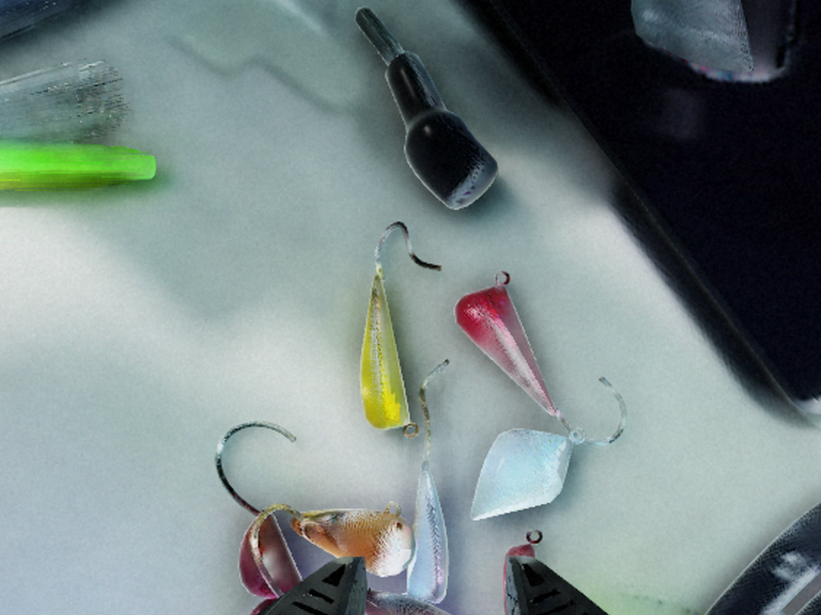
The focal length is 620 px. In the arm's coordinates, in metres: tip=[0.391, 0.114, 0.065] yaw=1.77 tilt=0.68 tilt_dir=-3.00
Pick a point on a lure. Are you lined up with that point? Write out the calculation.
Lure: at (28, 133)
Going straight down, the gripper lands at: (433, 528)
Gap right in the picture ≈ -0.112 m
Gap up in the picture ≈ 0.106 m
Picture right, in the arm's axes = (cos(yaw), sin(yaw)) = (cos(1.77), sin(1.77)) = (-0.198, 0.980)
Picture up, in the arm's axes = (-sin(yaw), cos(yaw)) = (-0.980, -0.198)
Move = gap right × picture right + gap up × picture up = -0.112 × (-0.198, 0.980) + 0.106 × (-0.980, -0.198) = (-0.082, -0.131) m
New position = tip + move = (0.391, 0.114) + (-0.082, -0.131) = (0.309, -0.017) m
Length of the move = √((-0.082)² + (-0.131)²) = 0.155 m
Lined up (within 0.02 m)? 0.155 ≥ 0.02, so no
